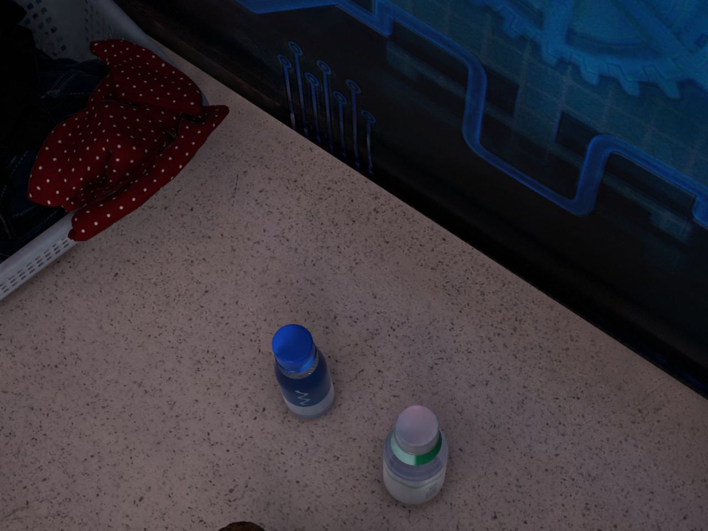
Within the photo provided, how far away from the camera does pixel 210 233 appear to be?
1.327m

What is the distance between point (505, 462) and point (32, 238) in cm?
49.7

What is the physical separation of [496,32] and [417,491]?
415 mm

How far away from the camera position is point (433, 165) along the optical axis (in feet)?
4.220

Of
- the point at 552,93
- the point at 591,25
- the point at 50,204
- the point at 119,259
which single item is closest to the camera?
the point at 591,25

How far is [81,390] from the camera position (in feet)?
4.136

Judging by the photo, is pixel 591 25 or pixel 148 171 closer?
pixel 591 25

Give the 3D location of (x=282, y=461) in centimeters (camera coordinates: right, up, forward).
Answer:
(-6.8, -18.7, 122.6)

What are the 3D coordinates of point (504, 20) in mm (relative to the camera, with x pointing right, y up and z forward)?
(117, 190, 999)

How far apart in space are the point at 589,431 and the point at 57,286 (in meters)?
0.550

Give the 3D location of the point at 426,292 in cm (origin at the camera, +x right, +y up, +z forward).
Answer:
(7.3, -2.8, 129.4)

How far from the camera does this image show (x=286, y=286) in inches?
51.20

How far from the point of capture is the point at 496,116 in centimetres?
112.2

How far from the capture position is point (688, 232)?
3.523 ft

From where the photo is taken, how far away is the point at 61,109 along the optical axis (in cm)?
128.4

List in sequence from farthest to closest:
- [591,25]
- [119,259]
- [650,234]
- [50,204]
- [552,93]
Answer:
1. [119,259]
2. [50,204]
3. [650,234]
4. [552,93]
5. [591,25]

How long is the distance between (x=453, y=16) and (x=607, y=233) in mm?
261

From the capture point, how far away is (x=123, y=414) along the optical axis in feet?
4.100

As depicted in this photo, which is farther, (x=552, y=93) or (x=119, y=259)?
(x=119, y=259)

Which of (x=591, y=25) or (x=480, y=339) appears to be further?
(x=480, y=339)

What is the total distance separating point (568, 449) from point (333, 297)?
0.908 ft

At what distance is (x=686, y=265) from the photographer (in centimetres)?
112.1

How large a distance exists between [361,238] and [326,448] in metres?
0.224
